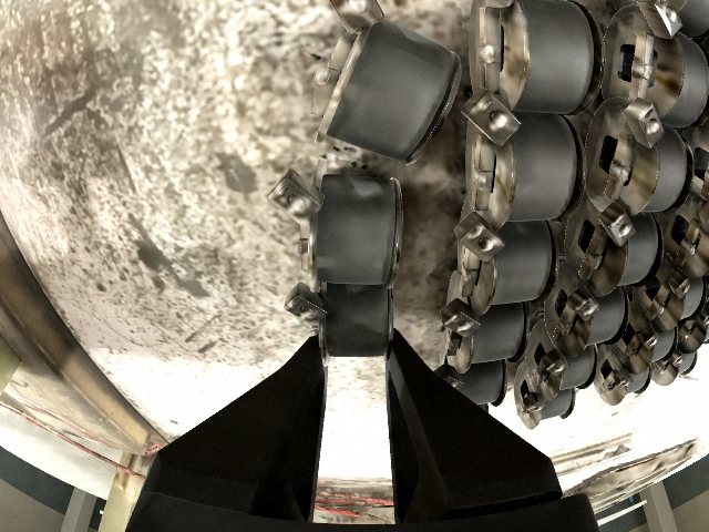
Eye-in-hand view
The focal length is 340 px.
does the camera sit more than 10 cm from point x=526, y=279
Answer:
no
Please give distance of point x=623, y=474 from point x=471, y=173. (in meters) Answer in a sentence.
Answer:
Point x=623, y=474 and point x=471, y=173 are 0.559 m apart.
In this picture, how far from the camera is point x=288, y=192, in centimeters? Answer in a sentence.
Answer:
Along the camera's viewing axis, point x=288, y=192 is 6.9 cm out.
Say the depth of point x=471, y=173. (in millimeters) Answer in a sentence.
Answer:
Point x=471, y=173 lies at roughly 90 mm from the camera.
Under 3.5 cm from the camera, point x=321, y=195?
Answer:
no
